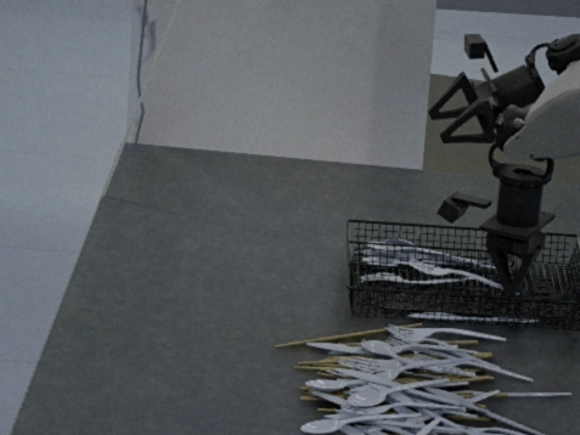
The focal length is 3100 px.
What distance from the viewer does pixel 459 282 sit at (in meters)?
4.251

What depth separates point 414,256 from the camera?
430.1cm

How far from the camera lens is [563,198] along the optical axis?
4606 mm

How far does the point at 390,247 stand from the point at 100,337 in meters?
0.510

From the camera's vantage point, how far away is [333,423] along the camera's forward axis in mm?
3765

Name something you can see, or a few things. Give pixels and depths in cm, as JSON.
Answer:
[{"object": "black wire cutlery basket", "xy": [388, 291], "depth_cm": 408.3}, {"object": "white plastic spoon", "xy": [377, 396], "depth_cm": 382.1}, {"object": "white knife", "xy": [349, 350], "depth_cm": 398.4}]

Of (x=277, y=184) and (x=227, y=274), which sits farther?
(x=277, y=184)

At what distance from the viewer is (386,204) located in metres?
4.531

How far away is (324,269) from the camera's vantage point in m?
4.271

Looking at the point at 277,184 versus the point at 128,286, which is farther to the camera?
the point at 277,184

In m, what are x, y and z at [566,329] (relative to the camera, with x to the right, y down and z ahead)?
(0.367, 0.149, 4.120)

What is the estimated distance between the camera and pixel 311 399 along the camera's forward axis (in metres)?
3.828

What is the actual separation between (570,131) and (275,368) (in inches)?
18.90

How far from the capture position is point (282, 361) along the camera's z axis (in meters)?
3.956

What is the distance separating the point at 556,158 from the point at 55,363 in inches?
26.79

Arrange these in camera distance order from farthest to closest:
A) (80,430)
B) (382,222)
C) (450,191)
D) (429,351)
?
(450,191)
(382,222)
(429,351)
(80,430)

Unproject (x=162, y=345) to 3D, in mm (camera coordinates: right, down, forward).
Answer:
(-164, 165, 3979)

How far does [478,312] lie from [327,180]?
579 mm
